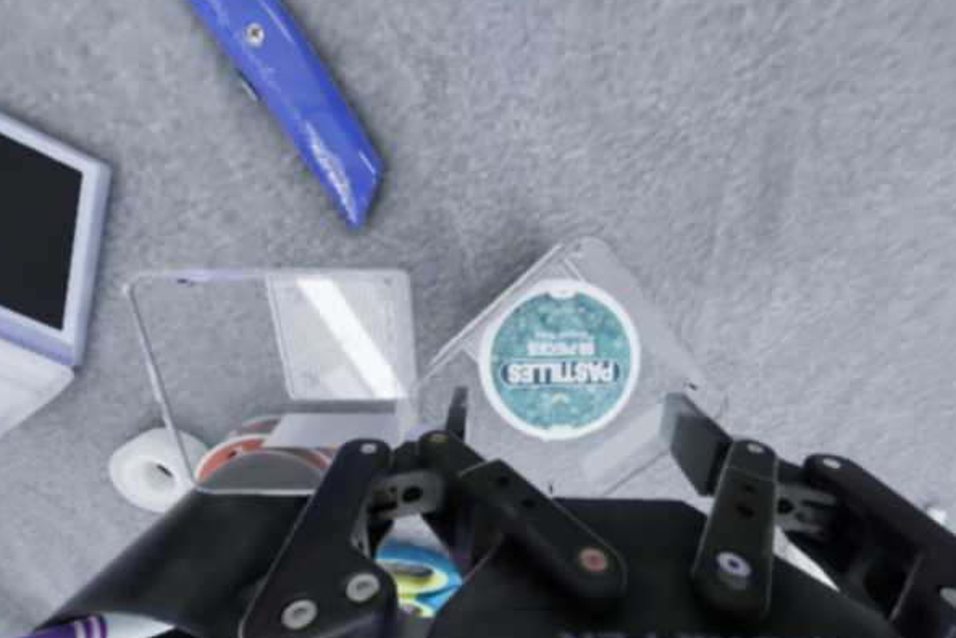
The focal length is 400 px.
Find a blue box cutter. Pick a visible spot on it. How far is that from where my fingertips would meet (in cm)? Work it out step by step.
Where the fingertips would meet: pixel (565, 400), depth: about 17.3 cm
Blue box cutter: pixel (234, 4), depth: about 16.9 cm
Forward = object depth - fingertip depth = 16.9 - 17.3 = -0.4 cm
Right of the fingertips: about -13.9 cm
Down from the fingertips: about -16.7 cm
Total distance = sqrt(forward^2 + right^2 + down^2) = sqrt((-0.4)^2 + (-13.9)^2 + (-16.7)^2) = 21.7 cm
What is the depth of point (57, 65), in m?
0.19
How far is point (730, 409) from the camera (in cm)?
25.9
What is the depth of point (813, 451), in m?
0.27
